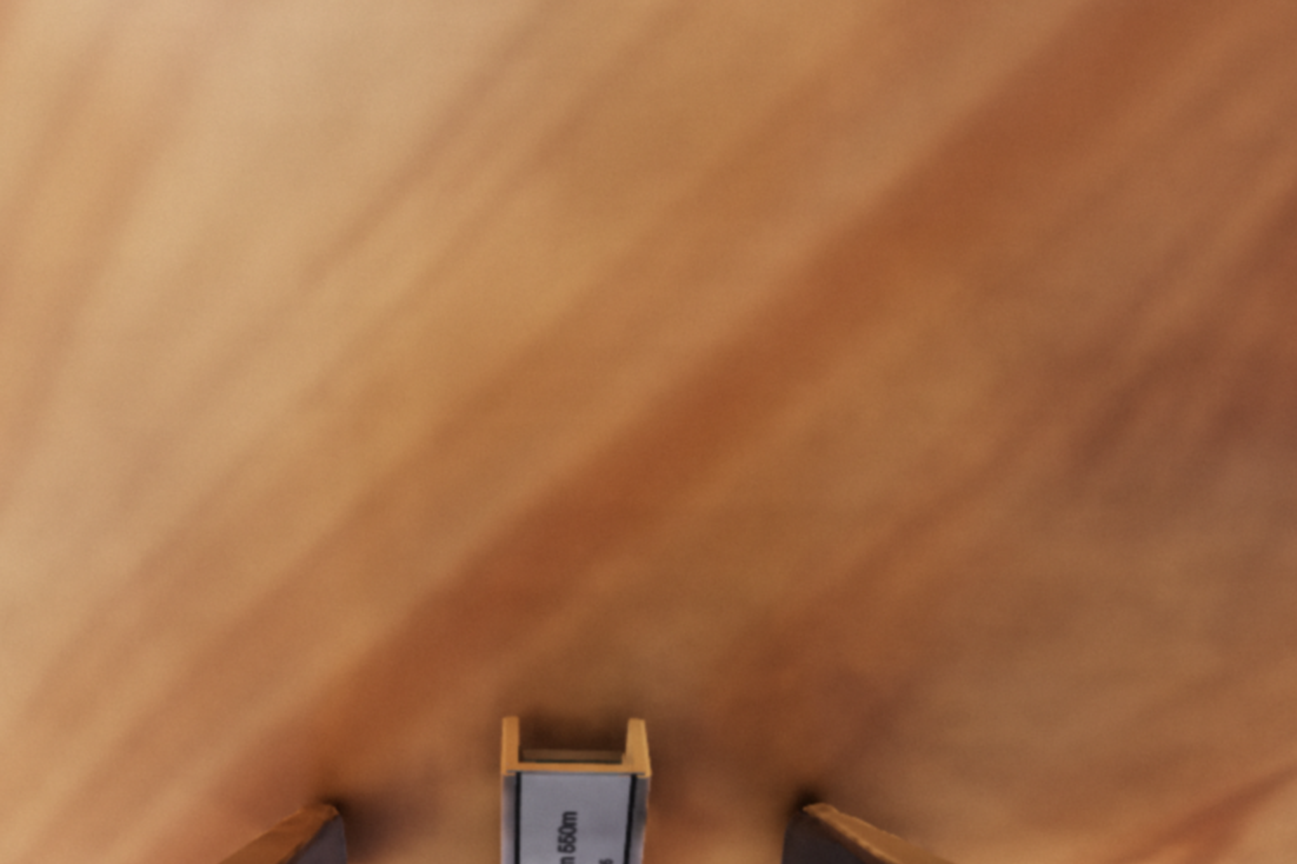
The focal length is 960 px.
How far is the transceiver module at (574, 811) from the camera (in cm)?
8.5
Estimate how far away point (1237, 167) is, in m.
0.07
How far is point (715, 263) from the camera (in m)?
0.07
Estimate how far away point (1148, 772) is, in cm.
9.5
